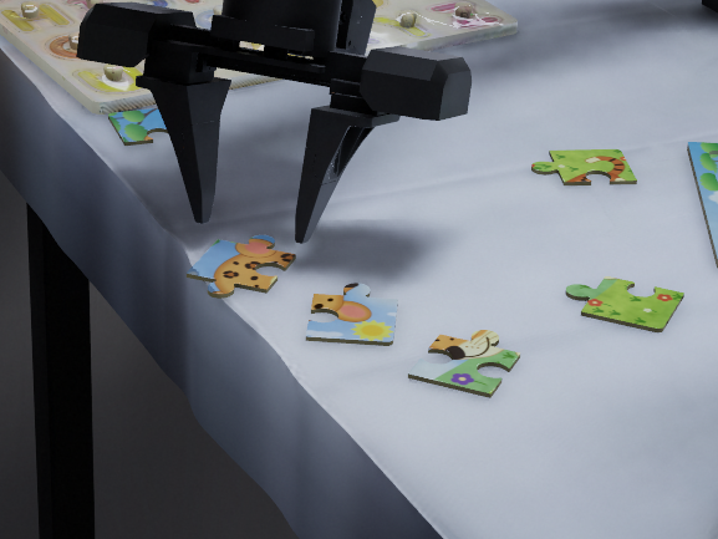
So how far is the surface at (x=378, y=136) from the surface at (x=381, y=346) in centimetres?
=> 23.6 centimetres
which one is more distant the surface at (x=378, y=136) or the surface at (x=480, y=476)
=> The surface at (x=378, y=136)
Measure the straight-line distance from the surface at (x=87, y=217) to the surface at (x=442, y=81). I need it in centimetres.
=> 28.8 centimetres
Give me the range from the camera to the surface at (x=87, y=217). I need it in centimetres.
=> 123.3 centimetres
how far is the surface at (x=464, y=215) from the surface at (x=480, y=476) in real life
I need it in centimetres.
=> 24.7 centimetres
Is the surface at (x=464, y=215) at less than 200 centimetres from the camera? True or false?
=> True
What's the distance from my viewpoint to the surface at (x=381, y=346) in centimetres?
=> 102.1 centimetres
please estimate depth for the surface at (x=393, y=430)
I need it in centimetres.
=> 95.7 centimetres
